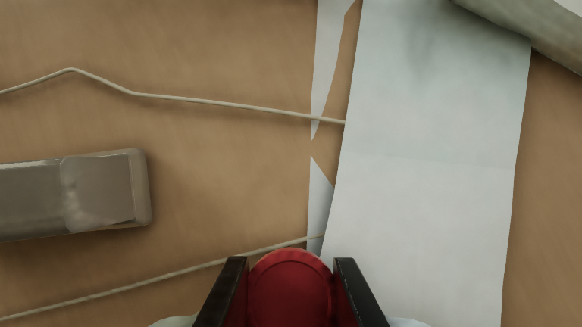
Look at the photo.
Q1. How long would a straight line from pixel column 211, row 265 to the white wire hanger near column 339, row 121 be?
A1. 9.1cm

Q2. How long would a straight line from pixel column 36, row 258 to pixel column 555, row 115 be?
A2. 26.2cm

Q3. How long would a straight line from pixel column 359, row 73 to pixel column 574, row 302 be?
A3. 13.6cm

Q4. How long would a straight line from pixel column 298, row 249 to pixel column 368, row 251 be?
A4. 3.6cm

Q5. the depth at pixel column 574, row 302?
A5. 11.2cm

Q6. If you measured from the camera, would pixel column 36, row 258 or pixel column 368, row 251 be closer?
A6. pixel column 368, row 251

Q7. Is pixel column 359, row 73 or is pixel column 298, row 249 the farther one from the camera?
A7. pixel column 359, row 73

Q8. Range to the white wire hanger near column 339, row 121?
A8. 11.8cm

